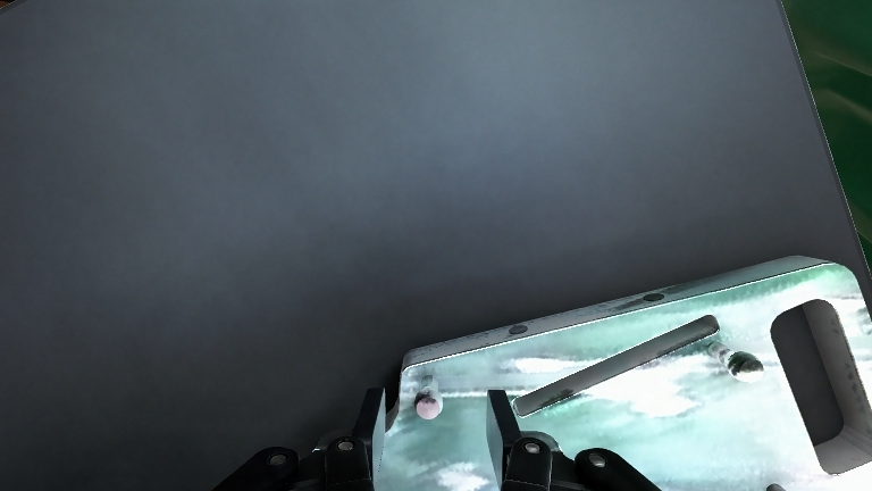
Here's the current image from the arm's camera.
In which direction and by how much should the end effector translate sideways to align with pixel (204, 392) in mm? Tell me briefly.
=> For pixel (204, 392): 120 millimeters to the left.
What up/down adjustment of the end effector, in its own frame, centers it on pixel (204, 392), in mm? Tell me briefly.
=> The gripper should go 15 millimeters down.
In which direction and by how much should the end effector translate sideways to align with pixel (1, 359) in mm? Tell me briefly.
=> For pixel (1, 359): 224 millimeters to the left.
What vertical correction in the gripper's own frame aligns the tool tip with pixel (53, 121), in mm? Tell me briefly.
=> Shift 122 millimeters up.
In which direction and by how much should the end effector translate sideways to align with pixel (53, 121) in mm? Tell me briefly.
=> For pixel (53, 121): 183 millimeters to the left.
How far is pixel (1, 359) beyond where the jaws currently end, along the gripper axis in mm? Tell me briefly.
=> It's 46 millimeters.
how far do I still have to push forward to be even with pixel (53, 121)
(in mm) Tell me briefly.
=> Pixel (53, 121): 45 millimeters.
